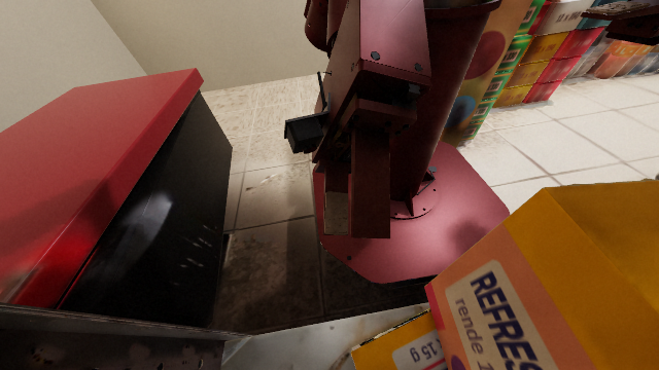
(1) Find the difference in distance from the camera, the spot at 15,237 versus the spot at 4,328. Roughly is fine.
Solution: 28 cm farther.
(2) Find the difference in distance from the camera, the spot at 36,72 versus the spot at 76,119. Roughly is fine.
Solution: 37 cm farther.
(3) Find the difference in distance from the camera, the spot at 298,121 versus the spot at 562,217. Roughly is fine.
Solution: 10 cm farther.
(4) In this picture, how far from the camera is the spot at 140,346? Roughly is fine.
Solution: That's 13 cm.
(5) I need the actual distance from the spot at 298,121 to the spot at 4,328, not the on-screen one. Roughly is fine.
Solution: Just about 17 cm.
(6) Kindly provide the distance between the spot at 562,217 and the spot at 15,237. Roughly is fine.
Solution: Best guess: 71 cm.
